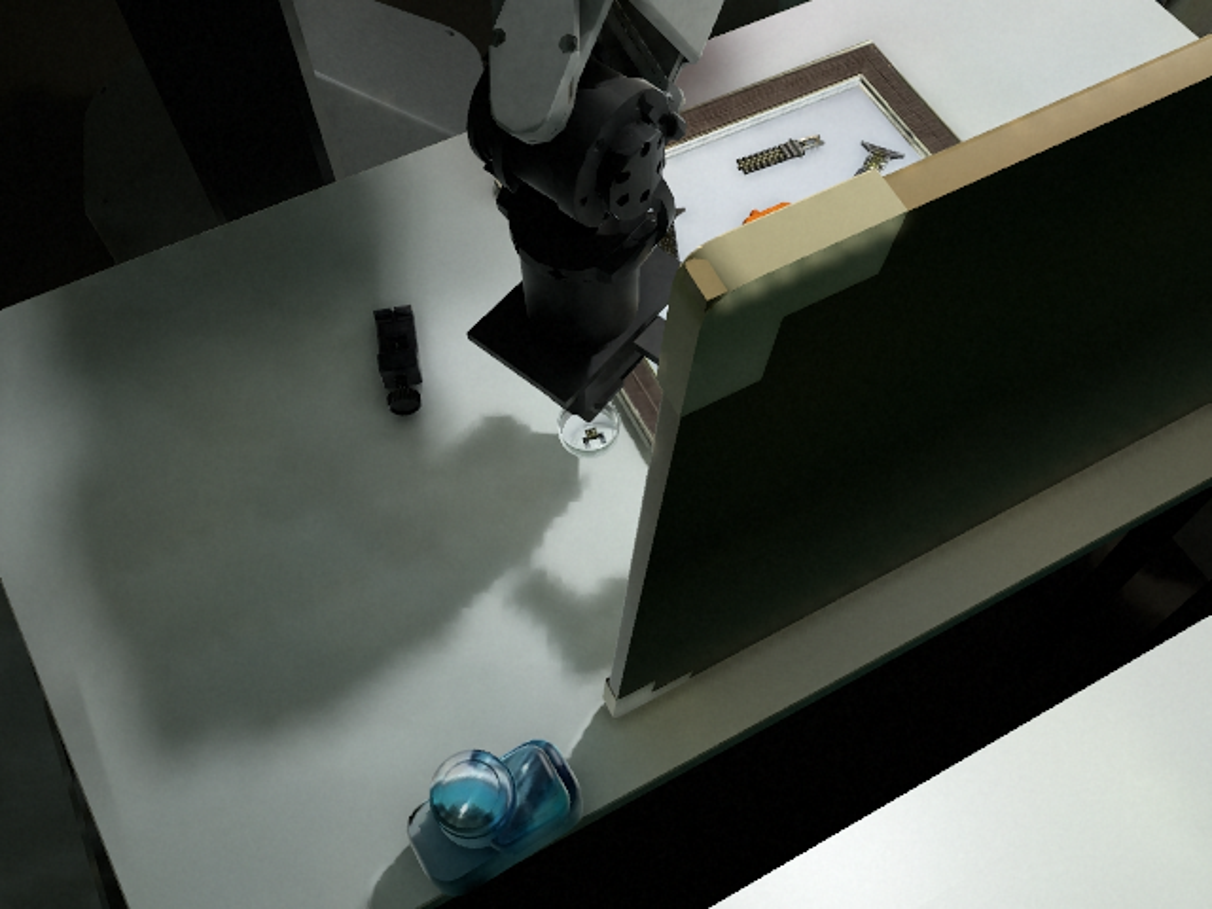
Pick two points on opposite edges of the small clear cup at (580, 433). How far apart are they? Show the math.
Actual span ≈ 3.8 cm
Edges: (559, 436), (619, 428)
Span in pixels = sqrt((619 - 559)^2 + (436 - 428)^2) = 61 px
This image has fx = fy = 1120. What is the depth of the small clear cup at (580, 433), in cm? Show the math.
Distance from the camera = focal length * actual span / span in pixels = 1120 * 3.8 / 61 = 69.8 cm
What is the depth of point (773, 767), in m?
1.319
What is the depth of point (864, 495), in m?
0.432
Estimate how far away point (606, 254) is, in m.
0.498
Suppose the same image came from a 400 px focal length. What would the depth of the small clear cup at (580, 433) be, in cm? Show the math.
Distance from the camera = focal length * actual span / span in pixels = 400 * 3.8 / 61 = 24.9 cm
